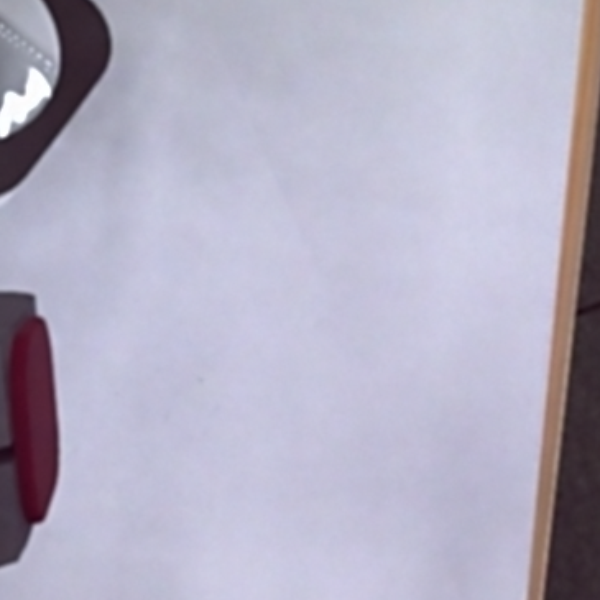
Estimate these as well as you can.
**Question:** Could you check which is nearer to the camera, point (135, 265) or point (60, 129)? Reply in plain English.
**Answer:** Looks like point (60, 129).

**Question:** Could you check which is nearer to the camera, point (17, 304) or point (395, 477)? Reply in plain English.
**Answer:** Looks like point (17, 304).

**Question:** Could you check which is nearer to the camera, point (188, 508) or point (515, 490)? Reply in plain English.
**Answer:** Looks like point (188, 508).

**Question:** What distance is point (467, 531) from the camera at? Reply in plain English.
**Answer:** Its depth is about 42.6 centimetres.

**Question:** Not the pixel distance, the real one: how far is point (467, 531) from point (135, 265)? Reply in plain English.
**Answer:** Looks like 19.9 centimetres.

